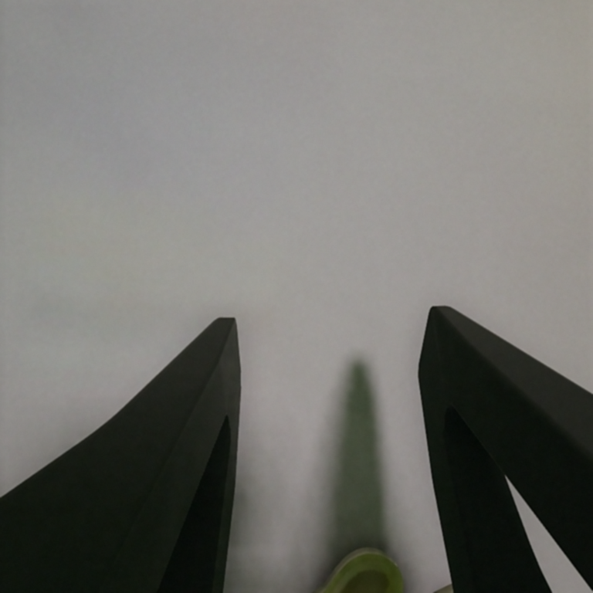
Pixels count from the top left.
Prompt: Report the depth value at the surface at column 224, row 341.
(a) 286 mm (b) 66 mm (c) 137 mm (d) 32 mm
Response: b

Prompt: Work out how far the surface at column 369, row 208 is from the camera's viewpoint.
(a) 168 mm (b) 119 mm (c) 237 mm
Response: b

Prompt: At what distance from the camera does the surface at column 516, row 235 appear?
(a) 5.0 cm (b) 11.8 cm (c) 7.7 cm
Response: b

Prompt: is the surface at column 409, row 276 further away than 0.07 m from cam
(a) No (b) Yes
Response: b

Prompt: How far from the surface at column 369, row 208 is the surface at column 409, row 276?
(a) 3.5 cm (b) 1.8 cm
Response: b

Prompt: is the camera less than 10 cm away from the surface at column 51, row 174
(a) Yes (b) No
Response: b

